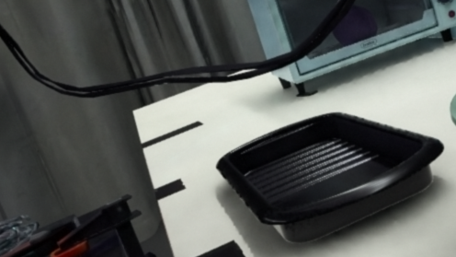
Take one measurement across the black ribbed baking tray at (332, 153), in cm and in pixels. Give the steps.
True size ≈ 14.8 cm
Edge pixels: (247, 206), (411, 131)
Apparent size = √((411 - 247)² + (206 - 131)²) = 180 px
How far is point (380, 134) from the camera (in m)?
0.48
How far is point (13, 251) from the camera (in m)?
0.63
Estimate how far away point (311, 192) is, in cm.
46.8
